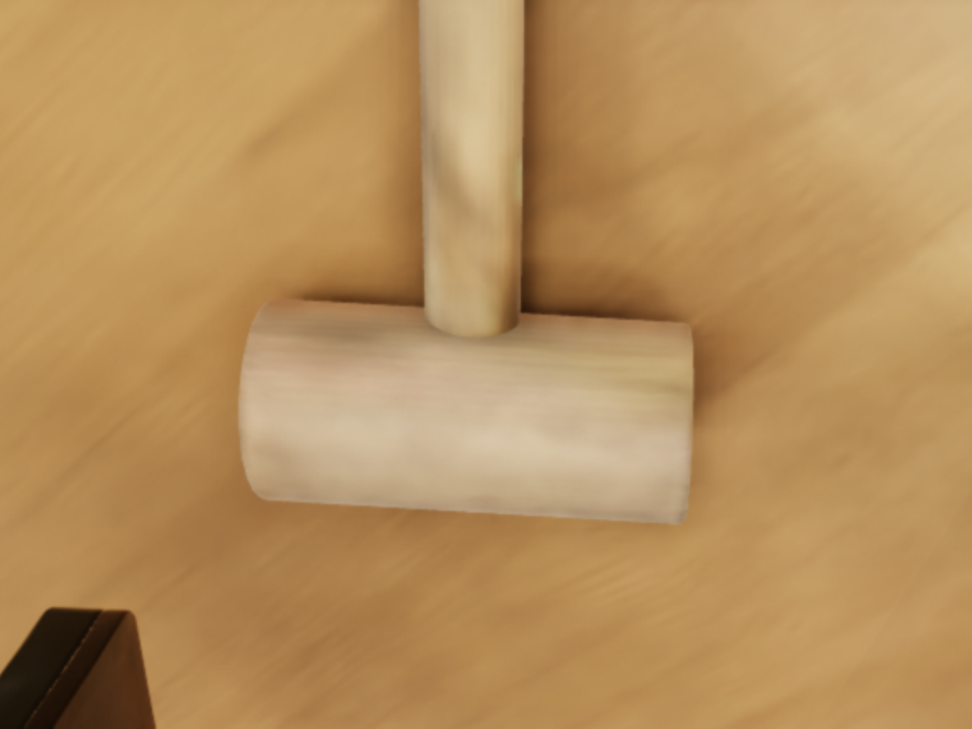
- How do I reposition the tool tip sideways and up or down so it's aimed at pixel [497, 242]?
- Translate 1.7cm left and 1.8cm up.
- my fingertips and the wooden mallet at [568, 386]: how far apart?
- 5.2cm away.
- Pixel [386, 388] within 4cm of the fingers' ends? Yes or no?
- no
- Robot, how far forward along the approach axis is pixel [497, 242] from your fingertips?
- 5.9cm.
